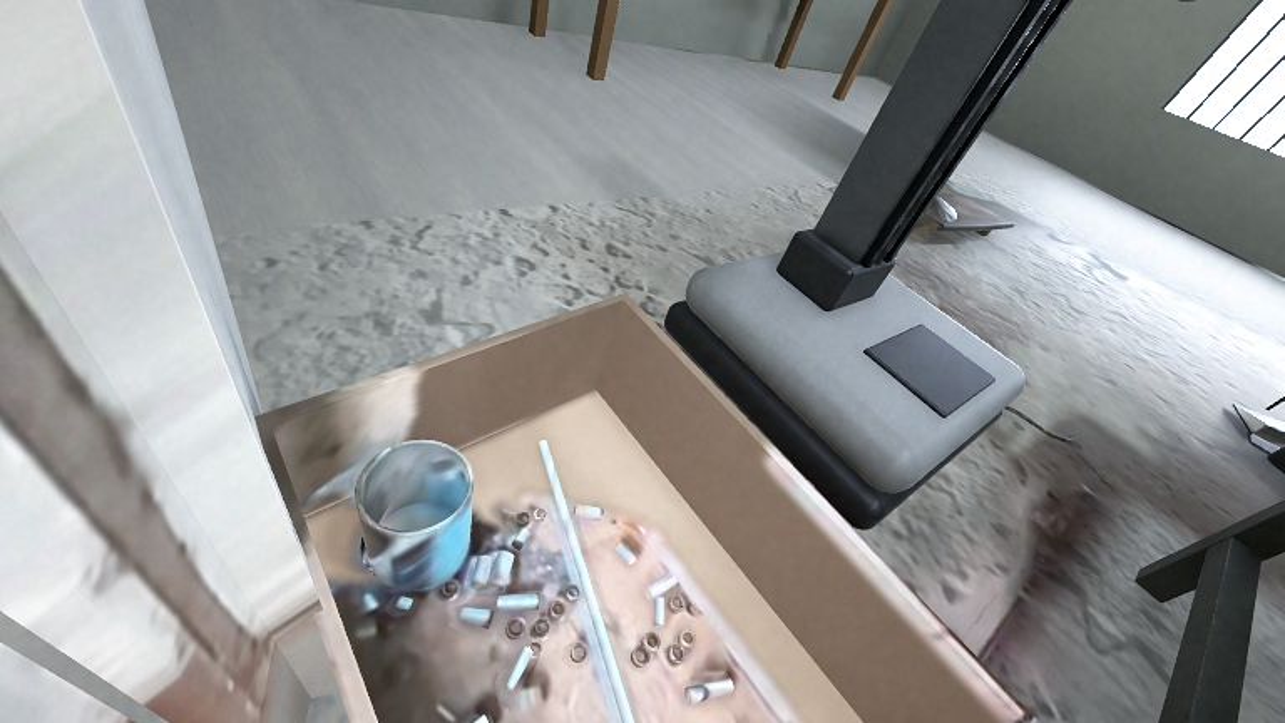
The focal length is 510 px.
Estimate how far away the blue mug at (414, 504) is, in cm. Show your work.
True span: about 16.7 cm
Edge pixels: (414, 440), (414, 590)
Span in the image = 590 - 440 = 150 px
Depth = focal length * true span / span in the image = 510 * 16.7 / 150 = 56.8 cm
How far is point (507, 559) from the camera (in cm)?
59.6
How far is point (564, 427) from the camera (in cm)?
78.3
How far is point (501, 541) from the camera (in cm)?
63.0
